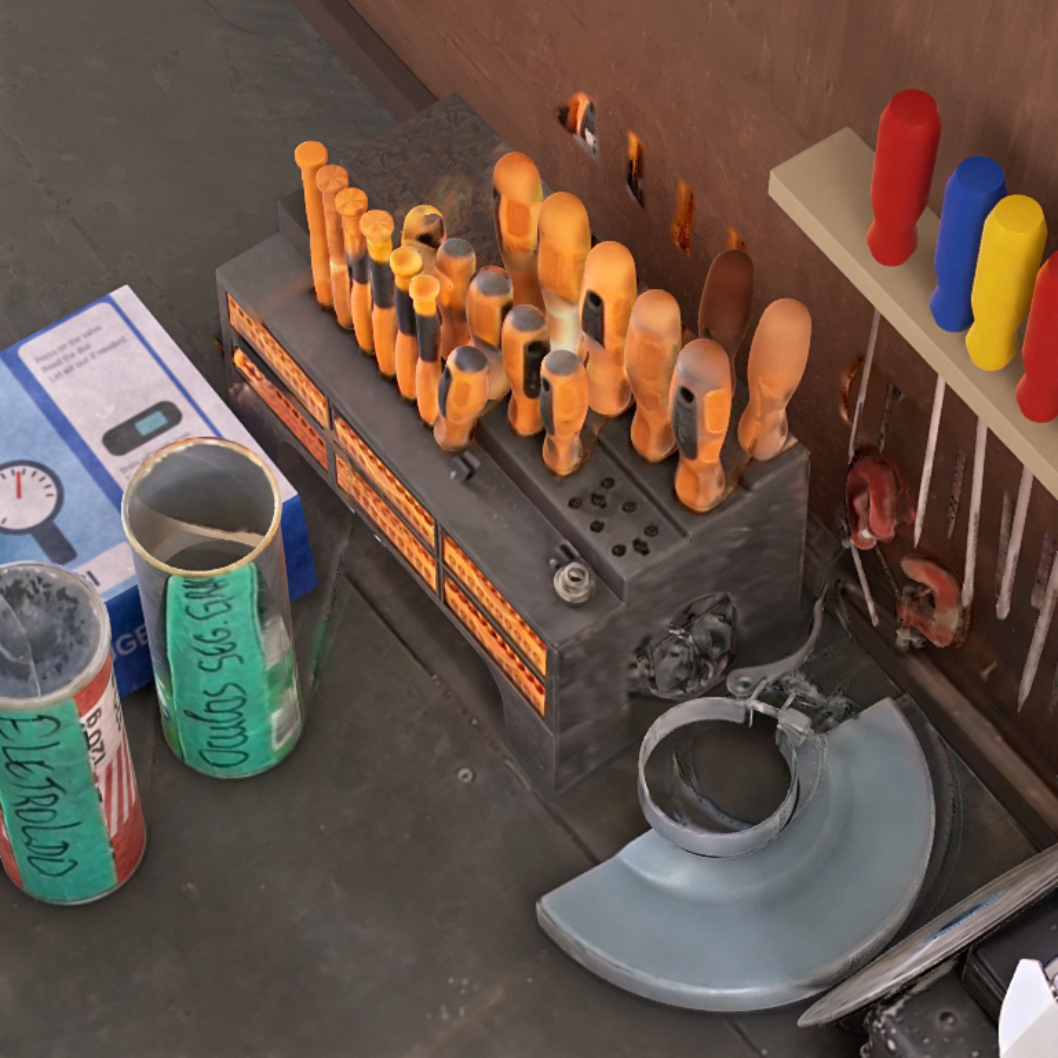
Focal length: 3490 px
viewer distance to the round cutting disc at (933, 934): 1.49 metres
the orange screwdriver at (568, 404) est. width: 0.02 metres
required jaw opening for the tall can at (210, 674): 0.06 metres
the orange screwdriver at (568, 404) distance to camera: 1.47 metres
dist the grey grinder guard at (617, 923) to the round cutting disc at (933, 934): 0.15 metres
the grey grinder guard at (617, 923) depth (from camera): 1.55 metres
